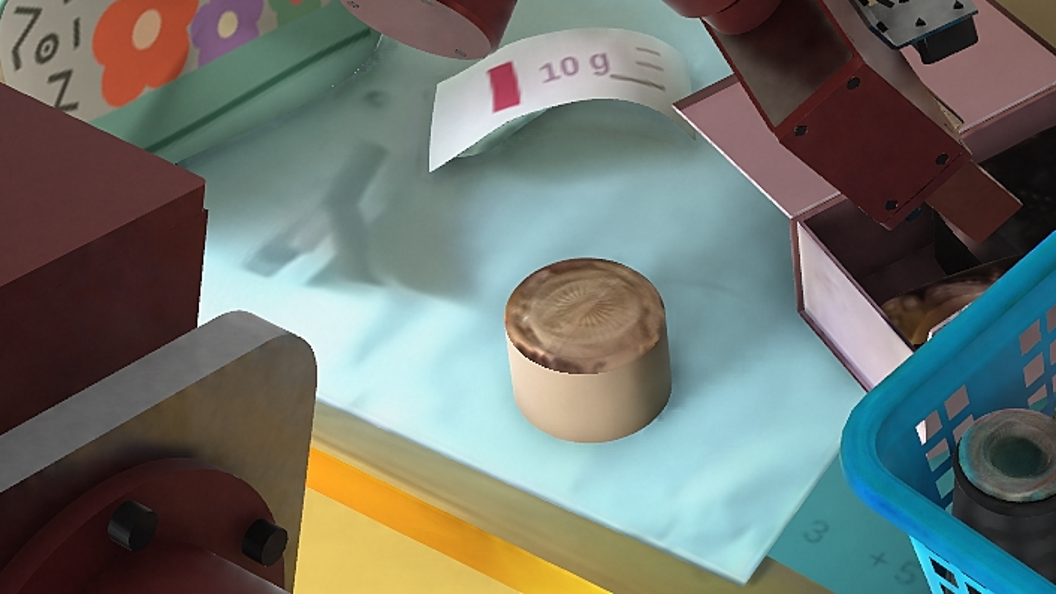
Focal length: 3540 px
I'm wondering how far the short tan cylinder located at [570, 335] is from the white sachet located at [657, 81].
About 17 centimetres.

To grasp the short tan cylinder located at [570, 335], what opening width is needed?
About 7 centimetres.

